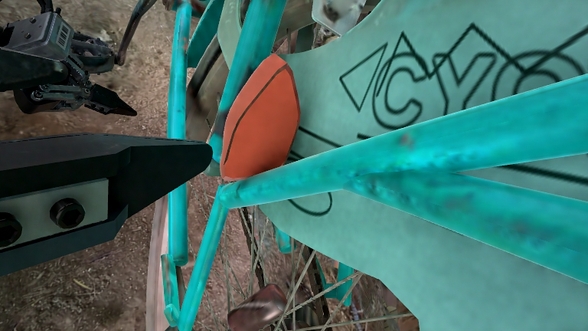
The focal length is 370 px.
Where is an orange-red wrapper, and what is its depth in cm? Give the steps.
Location: (269, 105)
Endpoints: (229, 110), (296, 132)
Size in the image = √((296 - 229)² + (132 - 110)²) = 71 px
Actual size ≈ 3.7 cm
Depth = focal length · actual size / size in the image = 370 · 3.7 / 71 = 19.3 cm
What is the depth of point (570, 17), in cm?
11.1
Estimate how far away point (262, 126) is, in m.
0.188
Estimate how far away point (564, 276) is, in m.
0.105
